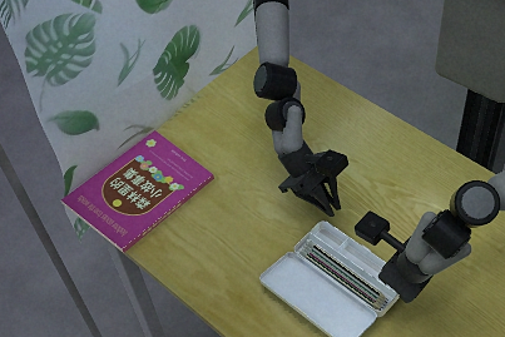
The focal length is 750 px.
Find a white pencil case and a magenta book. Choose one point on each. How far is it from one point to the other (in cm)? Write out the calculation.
White pencil case: pixel (292, 273), depth ≈ 132.8 cm
Magenta book: pixel (134, 202), depth ≈ 145.0 cm
Gap in the image plane ≈ 33.1 cm
Depth gap = 145.0 - 132.8 = 12.2 cm
Straight-line distance = √(gap in the image plane² + depth gap²) = √(33.1² + 12.2²) = 35.3 cm
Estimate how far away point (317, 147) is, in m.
1.540
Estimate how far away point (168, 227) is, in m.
1.426
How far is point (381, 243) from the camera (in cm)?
138.6
